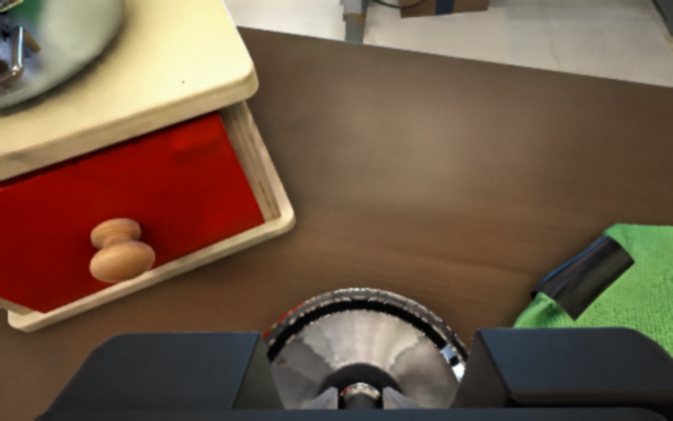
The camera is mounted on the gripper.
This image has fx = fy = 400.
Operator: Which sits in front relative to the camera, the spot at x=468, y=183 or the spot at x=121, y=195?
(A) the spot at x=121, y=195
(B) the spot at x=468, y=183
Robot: A
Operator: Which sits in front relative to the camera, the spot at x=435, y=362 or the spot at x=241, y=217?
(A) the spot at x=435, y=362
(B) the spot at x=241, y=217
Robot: A
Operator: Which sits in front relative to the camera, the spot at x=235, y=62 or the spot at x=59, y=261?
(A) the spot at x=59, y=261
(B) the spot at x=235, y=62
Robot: B
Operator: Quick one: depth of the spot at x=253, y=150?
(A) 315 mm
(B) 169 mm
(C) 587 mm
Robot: B
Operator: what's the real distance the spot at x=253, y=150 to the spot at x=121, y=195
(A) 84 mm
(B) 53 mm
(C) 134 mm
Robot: B
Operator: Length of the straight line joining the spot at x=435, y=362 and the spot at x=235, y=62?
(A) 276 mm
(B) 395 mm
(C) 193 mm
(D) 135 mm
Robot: D
